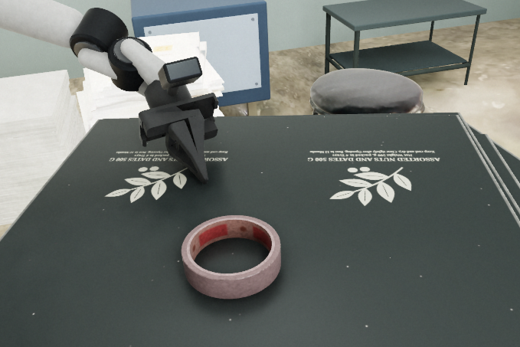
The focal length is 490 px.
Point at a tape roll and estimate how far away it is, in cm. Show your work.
Location: (211, 281)
Opposite edges: (182, 256), (280, 256)
Apparent span = 280 - 182 = 98 px
True span ≈ 9.2 cm
Distance from the camera = focal length · true span / apparent span = 490 · 9.2 / 98 = 46.0 cm
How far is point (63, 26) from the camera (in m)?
0.64
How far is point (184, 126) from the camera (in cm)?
59.0
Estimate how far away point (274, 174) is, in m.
0.61
